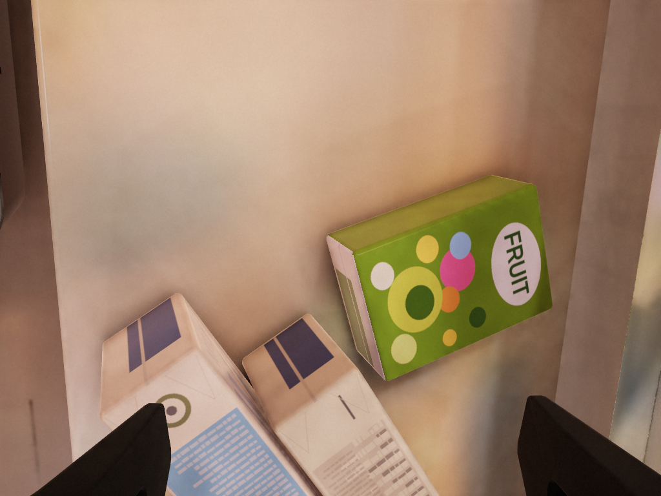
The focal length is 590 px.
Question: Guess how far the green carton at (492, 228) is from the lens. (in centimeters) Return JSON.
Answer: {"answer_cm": 26.0}

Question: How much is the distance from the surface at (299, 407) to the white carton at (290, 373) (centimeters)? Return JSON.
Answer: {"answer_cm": 2.4}

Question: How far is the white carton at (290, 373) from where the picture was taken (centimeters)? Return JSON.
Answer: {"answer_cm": 24.1}

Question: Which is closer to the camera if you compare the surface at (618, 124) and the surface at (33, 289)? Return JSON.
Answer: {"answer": "surface at (618, 124)"}

